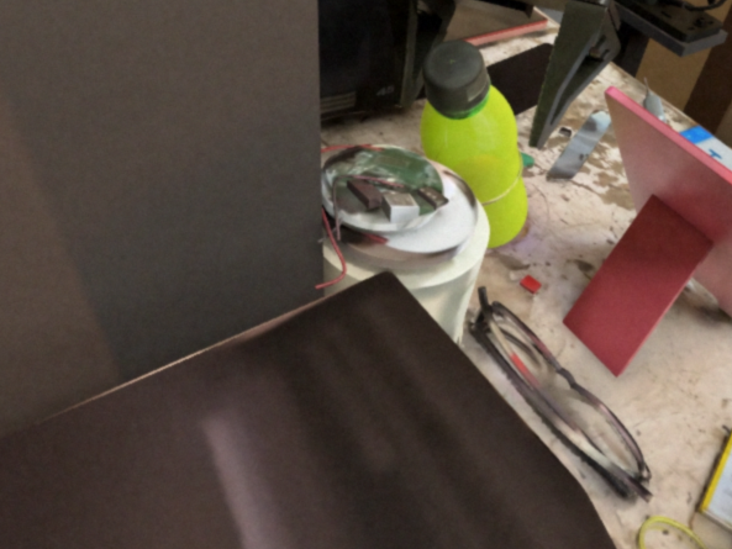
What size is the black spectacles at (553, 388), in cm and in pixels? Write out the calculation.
Physical size ≈ 14.0 cm
Endpoints: (476, 311), (649, 484)
Size in pixels = √((649 - 476)² + (484 - 311)²) = 245 px
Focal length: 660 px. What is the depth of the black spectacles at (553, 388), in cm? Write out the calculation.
Distance from the camera = focal length × physical size / size in pixels = 660 × 14.0 / 245 = 37.7 cm
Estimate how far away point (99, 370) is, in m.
0.280
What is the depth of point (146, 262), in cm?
25.6
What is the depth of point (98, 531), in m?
0.193
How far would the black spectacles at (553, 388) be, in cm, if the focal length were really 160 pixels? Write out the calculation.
Distance from the camera = focal length × physical size / size in pixels = 160 × 14.0 / 245 = 9.1 cm
